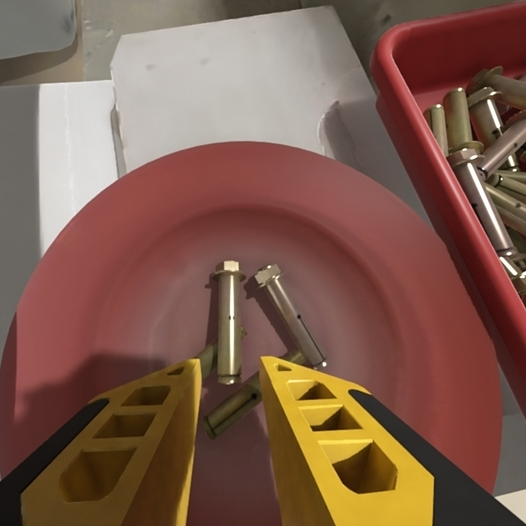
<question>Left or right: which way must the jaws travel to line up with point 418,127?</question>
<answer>I'd say right.</answer>
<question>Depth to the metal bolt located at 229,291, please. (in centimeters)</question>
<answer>I'd estimate 11.0 cm.</answer>
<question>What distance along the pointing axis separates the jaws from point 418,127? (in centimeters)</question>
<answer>5.6 cm from the fingertips.</answer>
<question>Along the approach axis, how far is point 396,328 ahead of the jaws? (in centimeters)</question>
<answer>1.5 cm or so.</answer>
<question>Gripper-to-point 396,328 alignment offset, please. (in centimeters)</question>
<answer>Correction is 8.1 cm to the right and 0.7 cm up.</answer>
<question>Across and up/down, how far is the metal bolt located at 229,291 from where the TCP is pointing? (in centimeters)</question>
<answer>About 0.1 cm to the right and 2.1 cm up.</answer>
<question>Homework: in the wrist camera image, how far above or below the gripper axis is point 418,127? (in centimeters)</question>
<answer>Should be 10.0 cm up.</answer>
